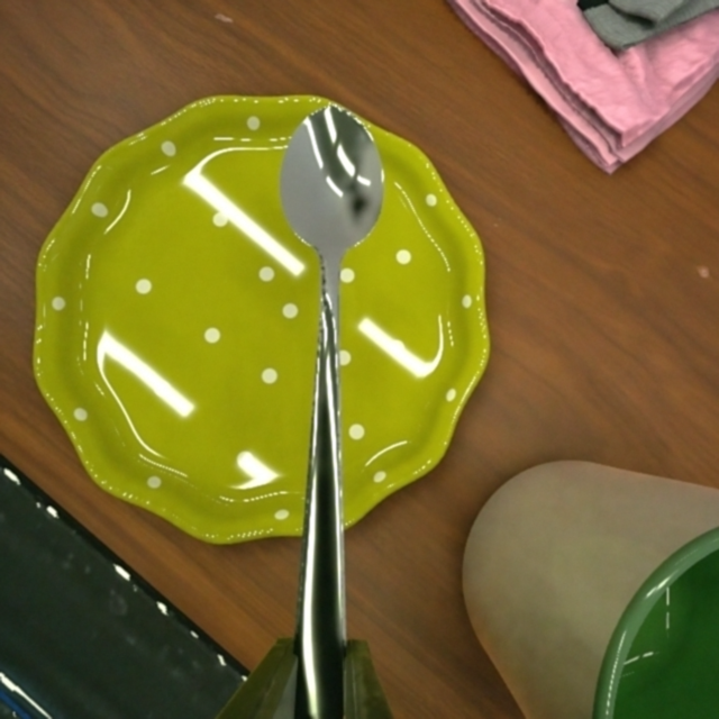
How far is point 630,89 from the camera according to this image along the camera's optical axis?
0.703 feet

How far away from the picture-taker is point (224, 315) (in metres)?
0.20

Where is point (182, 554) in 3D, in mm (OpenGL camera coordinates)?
(-79, -88, -199)

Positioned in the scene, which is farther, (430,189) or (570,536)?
(430,189)

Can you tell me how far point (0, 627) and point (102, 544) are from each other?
0.05 meters

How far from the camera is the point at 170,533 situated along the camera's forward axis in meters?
0.20

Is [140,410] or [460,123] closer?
[140,410]

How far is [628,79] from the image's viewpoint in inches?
8.51

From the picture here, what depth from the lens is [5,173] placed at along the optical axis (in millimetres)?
213

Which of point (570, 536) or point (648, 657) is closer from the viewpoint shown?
point (570, 536)

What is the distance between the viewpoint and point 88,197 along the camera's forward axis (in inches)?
7.66

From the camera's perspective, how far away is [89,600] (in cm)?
19.2

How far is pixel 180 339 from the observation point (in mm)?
202

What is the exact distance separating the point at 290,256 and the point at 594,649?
7.07 inches

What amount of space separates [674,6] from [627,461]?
8.44 inches

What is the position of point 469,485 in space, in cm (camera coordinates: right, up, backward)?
(5.2, -6.0, -20.8)

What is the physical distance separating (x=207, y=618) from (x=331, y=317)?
0.16m
